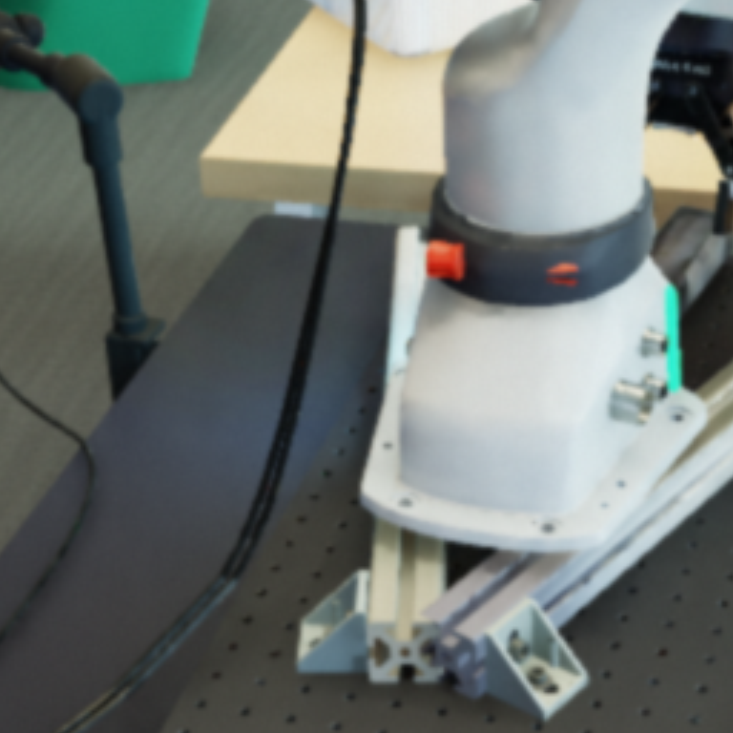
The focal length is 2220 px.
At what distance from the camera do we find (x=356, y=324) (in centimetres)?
156.5

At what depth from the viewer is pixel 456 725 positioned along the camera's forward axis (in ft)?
3.833

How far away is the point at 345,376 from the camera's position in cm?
150.5

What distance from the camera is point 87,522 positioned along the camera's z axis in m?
1.367

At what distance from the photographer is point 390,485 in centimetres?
124.6

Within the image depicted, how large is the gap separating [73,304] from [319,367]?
5.471 ft

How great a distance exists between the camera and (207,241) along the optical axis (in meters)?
3.283

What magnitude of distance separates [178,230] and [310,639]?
2.136 metres

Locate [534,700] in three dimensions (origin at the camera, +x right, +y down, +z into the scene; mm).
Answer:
(86, 172, 1167)

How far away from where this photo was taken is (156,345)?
1575 mm

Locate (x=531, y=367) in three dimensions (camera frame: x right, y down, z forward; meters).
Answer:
(0.088, 0.001, 1.208)

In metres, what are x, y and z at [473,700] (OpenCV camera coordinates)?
(0.056, 0.176, 1.186)

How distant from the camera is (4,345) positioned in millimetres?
3047

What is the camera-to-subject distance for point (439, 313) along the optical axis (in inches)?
48.87
